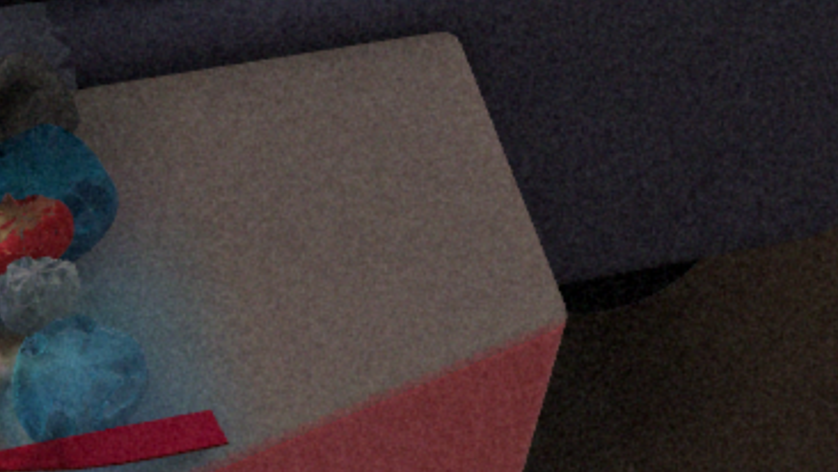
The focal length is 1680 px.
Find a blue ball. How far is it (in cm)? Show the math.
Location: (58, 365)
Opposite edges: (11, 387), (146, 362)
Size in pixels = √((146 - 11)² + (387 - 362)²) = 137 px
Actual size ≈ 4.6 cm
Distance from the camera = focal length · actual size / size in pixels = 1680 · 4.6 / 137 = 56.4 cm
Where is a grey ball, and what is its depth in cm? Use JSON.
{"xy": [17, 305], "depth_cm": 56.5}
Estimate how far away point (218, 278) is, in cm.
62.1
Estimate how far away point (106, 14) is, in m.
0.656
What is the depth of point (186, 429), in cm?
57.4
